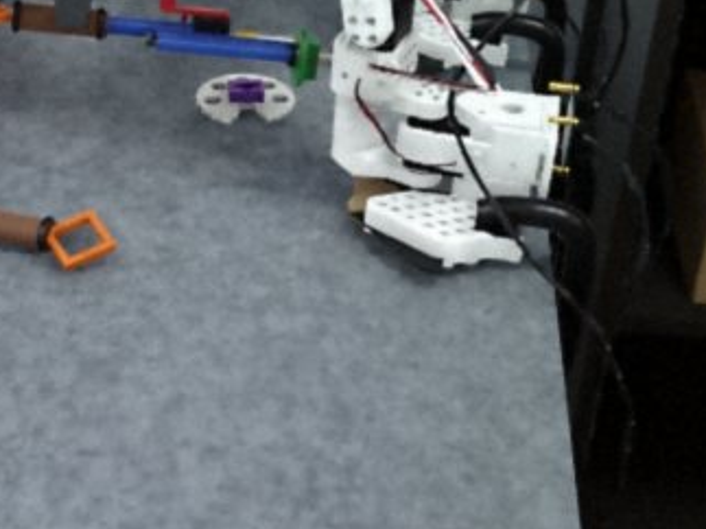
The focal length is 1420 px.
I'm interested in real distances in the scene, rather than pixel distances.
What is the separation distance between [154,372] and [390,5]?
0.223 m

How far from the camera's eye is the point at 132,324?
2.362 feet

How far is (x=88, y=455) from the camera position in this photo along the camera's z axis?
2.103 ft

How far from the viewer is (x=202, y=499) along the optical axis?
2.050 ft

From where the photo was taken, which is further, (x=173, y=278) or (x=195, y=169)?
(x=195, y=169)

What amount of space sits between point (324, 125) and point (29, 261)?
0.746 ft

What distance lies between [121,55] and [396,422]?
0.398m

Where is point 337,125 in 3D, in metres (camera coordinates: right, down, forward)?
(-0.009, -0.077, 0.781)

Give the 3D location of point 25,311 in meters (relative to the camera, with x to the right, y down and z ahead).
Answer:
(-0.169, 0.024, 0.722)

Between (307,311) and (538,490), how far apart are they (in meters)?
0.161

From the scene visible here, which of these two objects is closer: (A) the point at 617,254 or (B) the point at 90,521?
(B) the point at 90,521

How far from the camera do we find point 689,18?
143.2 centimetres

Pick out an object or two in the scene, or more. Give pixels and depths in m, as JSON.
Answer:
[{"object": "white disc", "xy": [252, 90], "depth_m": 0.903}]

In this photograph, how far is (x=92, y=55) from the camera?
954 mm

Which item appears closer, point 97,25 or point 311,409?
point 311,409

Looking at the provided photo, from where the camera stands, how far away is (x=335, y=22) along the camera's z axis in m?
1.019

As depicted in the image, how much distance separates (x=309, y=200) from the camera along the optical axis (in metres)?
0.826

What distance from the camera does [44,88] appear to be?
91.2cm
